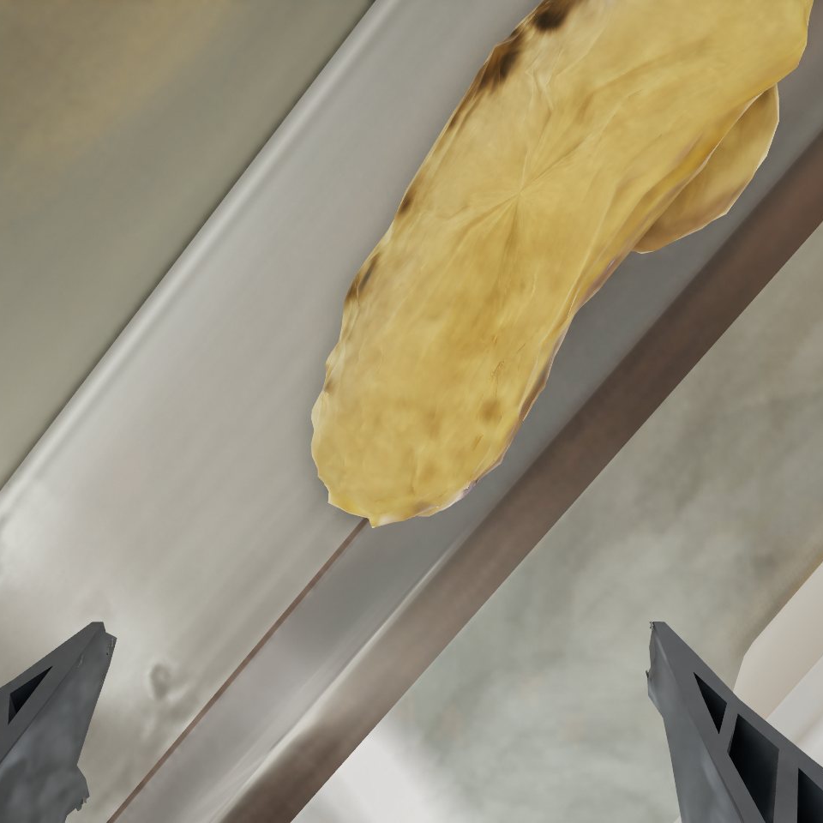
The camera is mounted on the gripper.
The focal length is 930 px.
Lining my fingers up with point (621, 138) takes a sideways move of 4.1 centimeters to the right.
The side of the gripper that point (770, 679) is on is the right.
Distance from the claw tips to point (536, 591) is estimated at 33.8 centimeters.
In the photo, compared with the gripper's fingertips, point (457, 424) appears higher.
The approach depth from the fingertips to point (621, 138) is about 8.8 centimeters.
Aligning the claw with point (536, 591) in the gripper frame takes 4.8 centimeters to the right and 21.1 centimeters down.
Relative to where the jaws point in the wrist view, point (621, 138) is 4.7 centimeters up.
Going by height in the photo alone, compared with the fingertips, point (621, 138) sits higher.
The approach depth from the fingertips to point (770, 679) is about 13.2 centimeters.
